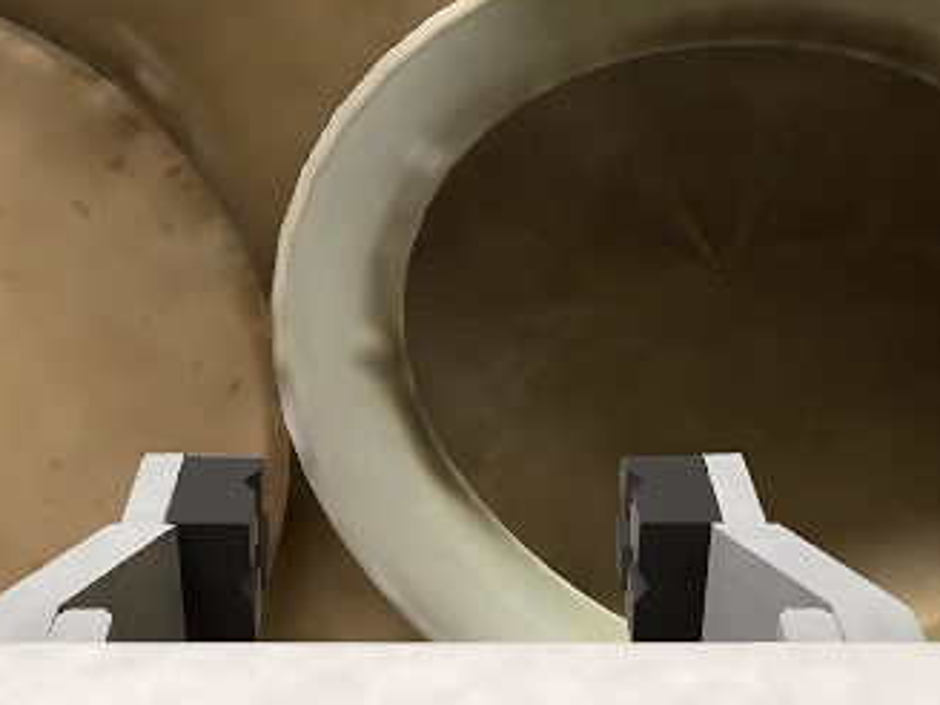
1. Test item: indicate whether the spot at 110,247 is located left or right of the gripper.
Left
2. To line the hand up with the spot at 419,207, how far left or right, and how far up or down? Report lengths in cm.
0 cm to the left, then 2 cm up
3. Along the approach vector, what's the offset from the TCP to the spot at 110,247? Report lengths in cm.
18 cm
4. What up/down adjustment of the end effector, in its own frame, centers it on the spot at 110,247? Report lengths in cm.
5 cm down
